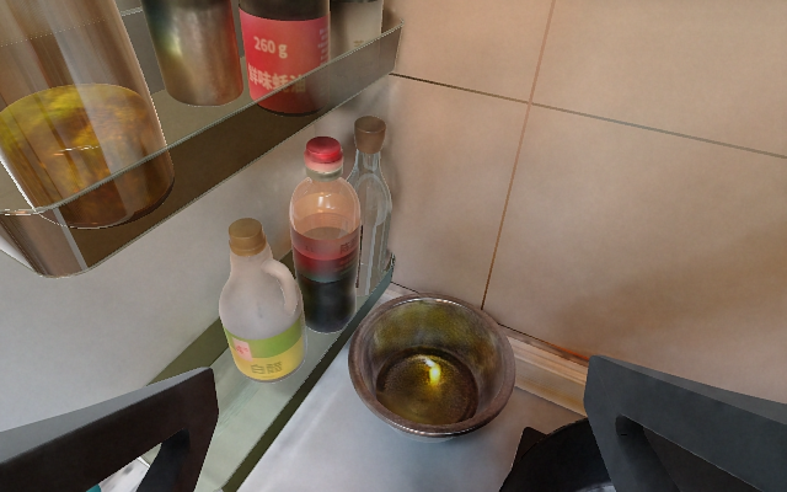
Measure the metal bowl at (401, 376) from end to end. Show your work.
Actual span ≈ 19.9 cm
Edges: (375, 308), (489, 422)
Apparent span = √((489 - 375)² + (422 - 308)²) = 161 px
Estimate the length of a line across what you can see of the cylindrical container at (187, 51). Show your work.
Actual span ≈ 5.6 cm
Edges: (156, 57), (237, 44)
Apparent span = √((237 - 156)² + (57 - 44)²) = 82 px
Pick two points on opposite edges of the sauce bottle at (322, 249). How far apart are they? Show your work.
Actual span ≈ 7.1 cm
Edges: (292, 249), (360, 249)
Apparent span = 360 - 292 = 68 px
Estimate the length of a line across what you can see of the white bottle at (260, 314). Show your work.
Actual span ≈ 7.9 cm
Edges: (222, 322), (303, 306)
Apparent span = √((303 - 222)² + (322 - 306)²) = 83 px
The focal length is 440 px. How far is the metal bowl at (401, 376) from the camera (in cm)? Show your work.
Distance = focal length × actual span / apparent span = 440 × 19.9 / 161 = 54.4 cm
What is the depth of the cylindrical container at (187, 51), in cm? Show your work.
Distance = focal length × actual span / apparent span = 440 × 5.6 / 82 = 30.0 cm
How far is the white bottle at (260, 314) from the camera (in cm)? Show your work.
Distance = focal length × actual span / apparent span = 440 × 7.9 / 83 = 41.9 cm
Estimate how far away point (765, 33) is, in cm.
30.2
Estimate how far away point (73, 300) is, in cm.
33.9
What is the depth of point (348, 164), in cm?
55.0
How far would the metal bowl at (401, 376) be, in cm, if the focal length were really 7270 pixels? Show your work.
Distance = focal length × actual span / apparent span = 7270 × 19.9 / 161 = 898.6 cm
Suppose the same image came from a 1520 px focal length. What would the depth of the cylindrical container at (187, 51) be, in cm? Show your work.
Distance = focal length × actual span / apparent span = 1520 × 5.6 / 82 = 103.8 cm
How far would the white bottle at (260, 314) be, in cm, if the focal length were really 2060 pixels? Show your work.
Distance = focal length × actual span / apparent span = 2060 × 7.9 / 83 = 196.1 cm
